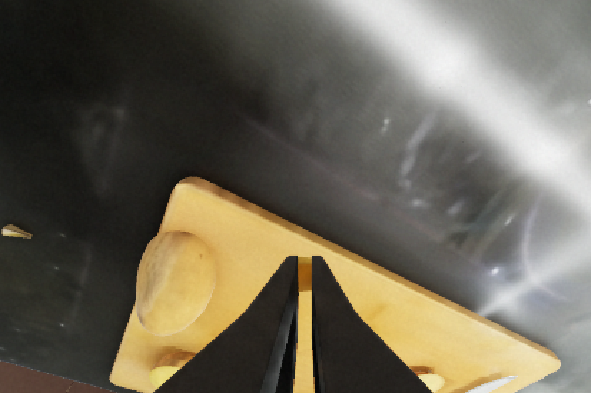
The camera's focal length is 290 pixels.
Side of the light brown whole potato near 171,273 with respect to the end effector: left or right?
left
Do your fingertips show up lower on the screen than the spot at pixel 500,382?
no
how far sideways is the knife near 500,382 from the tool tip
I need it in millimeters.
162 millimeters to the right
